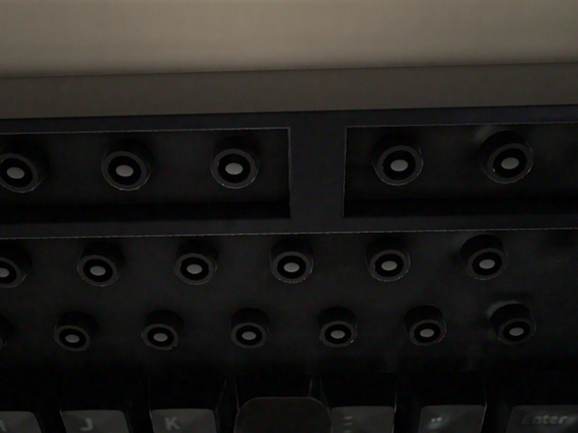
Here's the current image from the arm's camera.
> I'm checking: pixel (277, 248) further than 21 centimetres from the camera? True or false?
false
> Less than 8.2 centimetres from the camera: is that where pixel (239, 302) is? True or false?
false
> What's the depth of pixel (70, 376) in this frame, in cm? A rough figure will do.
about 14 centimetres
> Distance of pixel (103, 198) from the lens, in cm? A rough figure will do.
about 11 centimetres
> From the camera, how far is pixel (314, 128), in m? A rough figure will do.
about 0.10 metres
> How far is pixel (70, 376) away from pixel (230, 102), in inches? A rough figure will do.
about 3 inches
